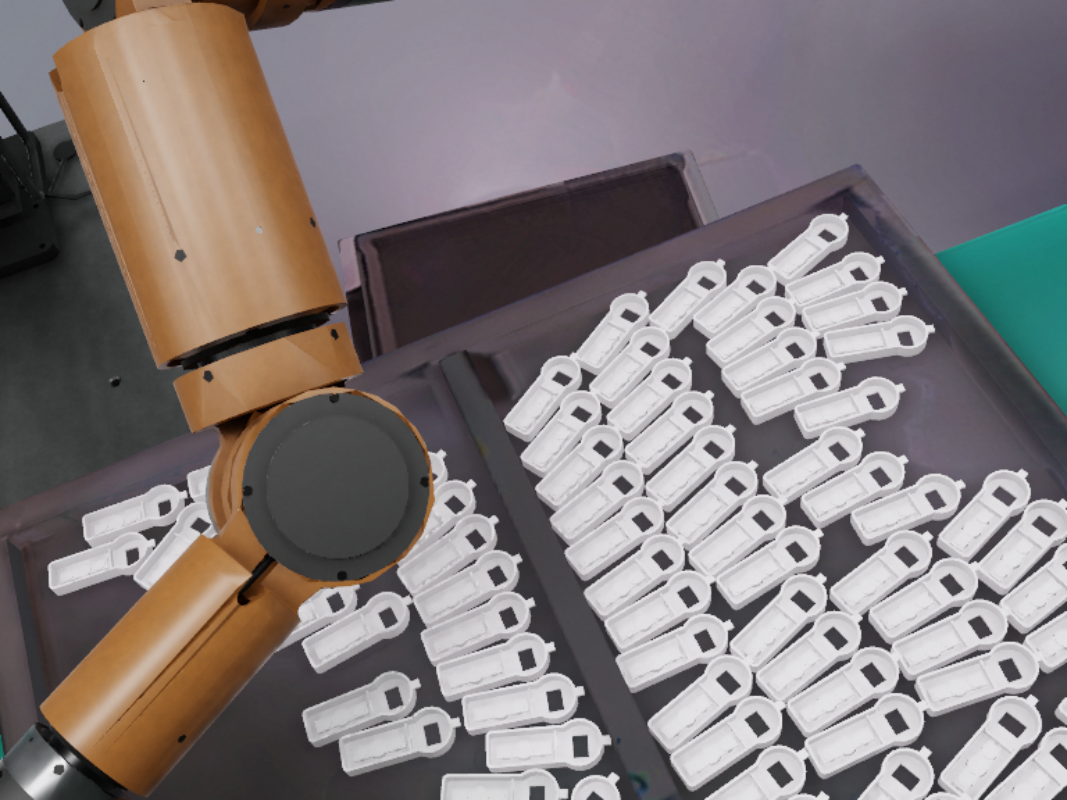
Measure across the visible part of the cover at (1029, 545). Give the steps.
Real span ≈ 1.8 cm
Endpoints: (1011, 530), (1041, 556)
Span in the image = sqrt((1041 - 1011)^2 + (556 - 530)^2) = 40 px
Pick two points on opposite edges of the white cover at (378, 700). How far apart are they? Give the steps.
Real span ≈ 5.8 cm
Endpoints: (304, 726), (420, 686)
Span in the image = sqrt((420 - 304)^2 + (726 - 686)^2) = 123 px
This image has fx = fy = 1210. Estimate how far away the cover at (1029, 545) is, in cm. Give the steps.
Depth = focal length * real span / span in the image = 1210 * 1.8 / 40 = 54.5 cm
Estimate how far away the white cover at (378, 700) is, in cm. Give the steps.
Depth = focal length * real span / span in the image = 1210 * 5.8 / 123 = 57.1 cm
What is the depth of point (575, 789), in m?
0.540
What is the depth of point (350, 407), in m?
0.471
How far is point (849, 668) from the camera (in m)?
0.557
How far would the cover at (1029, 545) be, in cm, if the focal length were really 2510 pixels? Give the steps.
Depth = focal length * real span / span in the image = 2510 * 1.8 / 40 = 113.0 cm
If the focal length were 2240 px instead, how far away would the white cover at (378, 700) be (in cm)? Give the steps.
Depth = focal length * real span / span in the image = 2240 * 5.8 / 123 = 105.6 cm
